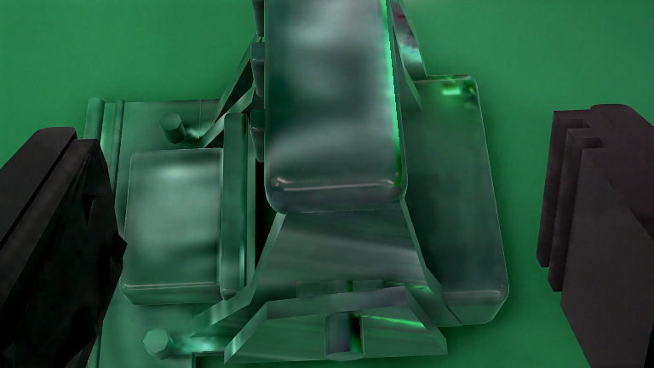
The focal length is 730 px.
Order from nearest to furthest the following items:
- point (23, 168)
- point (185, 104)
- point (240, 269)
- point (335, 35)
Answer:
point (23, 168) → point (335, 35) → point (240, 269) → point (185, 104)

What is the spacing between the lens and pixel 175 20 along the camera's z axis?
154 mm

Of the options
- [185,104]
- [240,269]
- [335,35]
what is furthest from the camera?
[185,104]

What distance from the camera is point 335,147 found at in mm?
75

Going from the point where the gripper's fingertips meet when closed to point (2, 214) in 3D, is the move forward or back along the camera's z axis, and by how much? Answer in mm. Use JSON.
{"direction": "back", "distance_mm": 17}

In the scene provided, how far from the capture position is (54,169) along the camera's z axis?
6.1cm

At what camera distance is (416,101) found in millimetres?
121

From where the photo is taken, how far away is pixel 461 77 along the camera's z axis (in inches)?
5.01

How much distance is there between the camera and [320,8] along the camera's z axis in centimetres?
8.3

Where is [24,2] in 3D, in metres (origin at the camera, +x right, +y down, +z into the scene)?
(-0.065, -0.039, 0.156)

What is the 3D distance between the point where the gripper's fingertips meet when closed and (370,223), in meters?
0.01

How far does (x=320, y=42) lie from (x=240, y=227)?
0.134 feet

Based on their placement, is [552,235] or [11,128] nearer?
[552,235]

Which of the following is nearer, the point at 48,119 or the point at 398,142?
the point at 398,142

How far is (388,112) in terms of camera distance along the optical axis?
7.7 centimetres

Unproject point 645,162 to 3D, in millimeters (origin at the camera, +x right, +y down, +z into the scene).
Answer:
(25, -2, 58)

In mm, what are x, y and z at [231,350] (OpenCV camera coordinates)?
(-15, 26, 114)

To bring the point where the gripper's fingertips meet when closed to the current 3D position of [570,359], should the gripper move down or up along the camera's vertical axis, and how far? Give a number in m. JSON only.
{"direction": "down", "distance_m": 0.028}

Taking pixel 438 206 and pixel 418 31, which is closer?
pixel 438 206

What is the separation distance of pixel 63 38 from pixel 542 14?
0.328ft

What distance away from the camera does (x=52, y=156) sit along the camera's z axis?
63 millimetres

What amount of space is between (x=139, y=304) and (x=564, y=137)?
0.08m

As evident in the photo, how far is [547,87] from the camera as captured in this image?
0.475ft

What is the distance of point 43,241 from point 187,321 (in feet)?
0.23

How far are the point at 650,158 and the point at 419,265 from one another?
1.54 inches

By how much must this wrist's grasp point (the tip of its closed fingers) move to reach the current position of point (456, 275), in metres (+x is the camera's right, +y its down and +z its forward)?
(0.019, 0.013, 0.040)

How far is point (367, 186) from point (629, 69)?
95 millimetres
